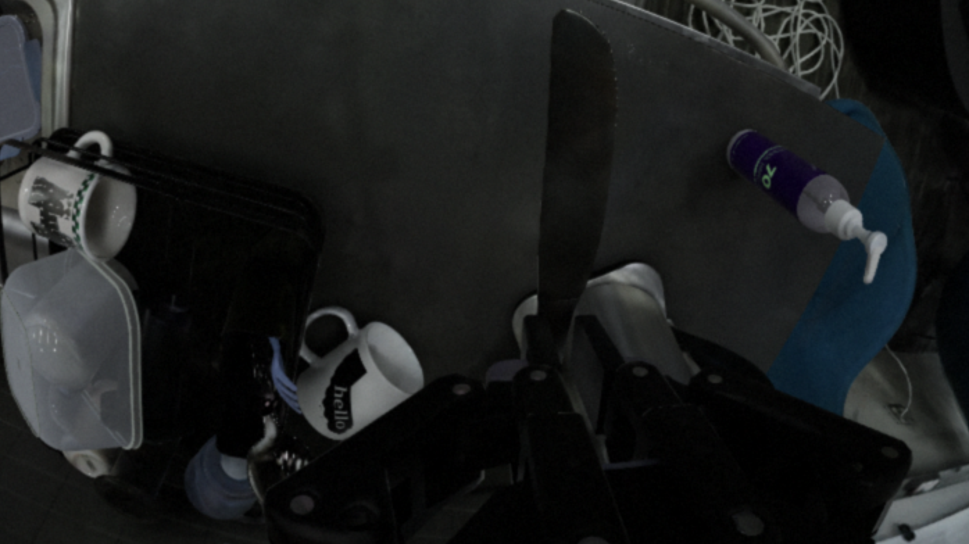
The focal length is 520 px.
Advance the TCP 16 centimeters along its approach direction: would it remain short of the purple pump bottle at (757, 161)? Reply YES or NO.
YES
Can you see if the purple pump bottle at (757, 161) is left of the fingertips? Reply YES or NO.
NO
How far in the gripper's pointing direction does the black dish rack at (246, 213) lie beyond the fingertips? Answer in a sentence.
Along the gripper's pointing direction, the black dish rack at (246, 213) lies ahead of the fingertips by 19.1 centimeters.
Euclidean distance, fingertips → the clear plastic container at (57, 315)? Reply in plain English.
Straight-line range from the fingertips to the clear plastic container at (57, 315): 37.3 centimeters.
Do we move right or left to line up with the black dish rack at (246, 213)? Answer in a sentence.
The side of the gripper that the black dish rack at (246, 213) is on is the left.
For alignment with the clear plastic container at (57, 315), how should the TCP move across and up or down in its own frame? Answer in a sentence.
To center the clear plastic container at (57, 315) on the tool axis, the gripper moves 34.0 centimeters to the left and 6.6 centimeters down.
